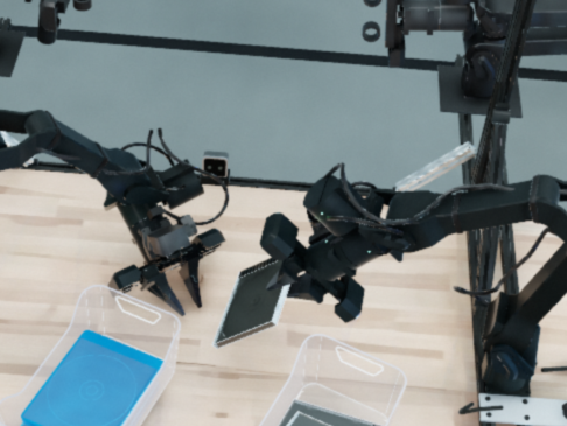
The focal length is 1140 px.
camera-nearest of pixel (18,98) and the clear plastic bin near (368,402): the clear plastic bin near (368,402)
the black jewel case near (240,319) depth (from camera): 1.63 metres
depth at pixel (312,78): 3.27 metres
estimated depth of pixel (489,141): 1.75 metres
foreground pick, pixel (88,69) vs pixel (190,411): pixel (190,411)
